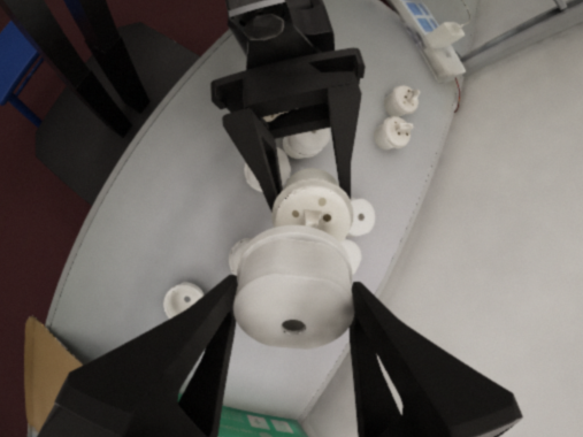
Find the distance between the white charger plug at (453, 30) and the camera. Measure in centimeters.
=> 34.3 centimeters
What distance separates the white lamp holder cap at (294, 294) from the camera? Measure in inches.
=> 3.4 inches
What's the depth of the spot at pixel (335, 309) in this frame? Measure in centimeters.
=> 9.1 centimeters
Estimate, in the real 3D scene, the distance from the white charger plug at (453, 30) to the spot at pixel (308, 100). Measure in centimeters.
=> 43.1 centimeters
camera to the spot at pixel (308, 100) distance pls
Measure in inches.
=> 6.1 inches
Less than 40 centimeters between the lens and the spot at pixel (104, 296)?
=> Yes
